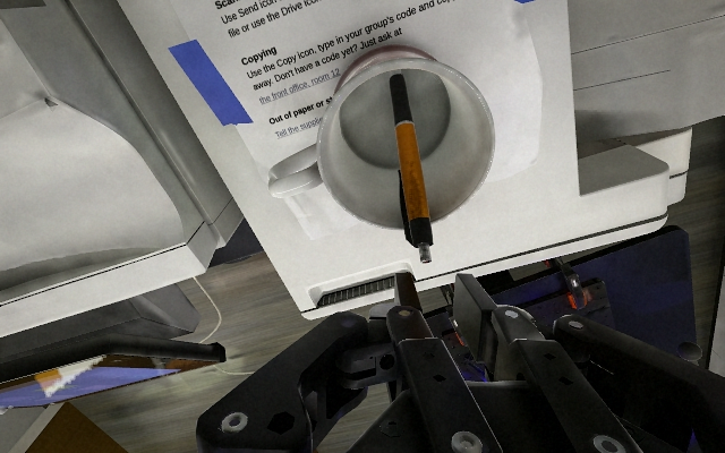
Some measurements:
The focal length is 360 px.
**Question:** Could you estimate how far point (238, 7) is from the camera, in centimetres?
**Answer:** 23.5 centimetres

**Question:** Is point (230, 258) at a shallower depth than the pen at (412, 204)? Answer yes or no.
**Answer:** No

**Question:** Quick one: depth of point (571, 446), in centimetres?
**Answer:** 6.6 centimetres

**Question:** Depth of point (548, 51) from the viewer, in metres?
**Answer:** 0.247 metres

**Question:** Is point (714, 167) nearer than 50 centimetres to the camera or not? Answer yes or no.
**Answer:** No

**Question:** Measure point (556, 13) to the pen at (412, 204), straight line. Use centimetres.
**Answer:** 16.5 centimetres

